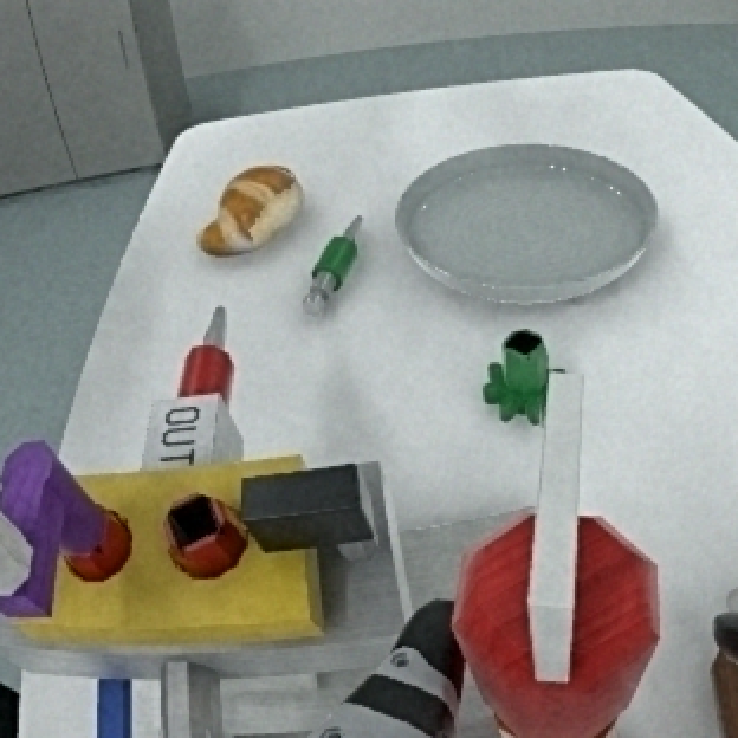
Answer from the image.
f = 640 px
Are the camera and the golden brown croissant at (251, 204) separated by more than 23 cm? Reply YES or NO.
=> YES
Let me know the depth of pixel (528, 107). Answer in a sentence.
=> In camera coordinates, pixel (528, 107) has a depth of 60.1 cm.
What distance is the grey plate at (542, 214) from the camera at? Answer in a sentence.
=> From where the picture was taken, the grey plate at (542, 214) is about 44.5 cm away.
